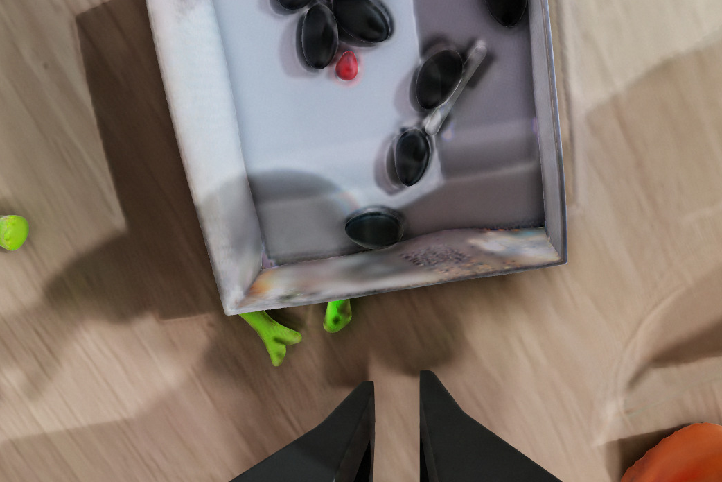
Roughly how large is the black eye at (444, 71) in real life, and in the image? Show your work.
True span: about 1.3 cm
Edges: (417, 99), (460, 56)
Apparent span = sqrt((460 - 417)^2 + (99 - 56)^2) = 61 px
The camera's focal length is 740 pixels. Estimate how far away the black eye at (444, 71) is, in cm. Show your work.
Depth = focal length * true span / apparent span = 740 * 1.3 / 61 = 15.8 cm
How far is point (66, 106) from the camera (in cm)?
16.6
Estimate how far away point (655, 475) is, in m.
0.176
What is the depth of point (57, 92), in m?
0.166
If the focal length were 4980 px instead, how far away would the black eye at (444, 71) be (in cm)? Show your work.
Depth = focal length * true span / apparent span = 4980 * 1.3 / 61 = 106.1 cm
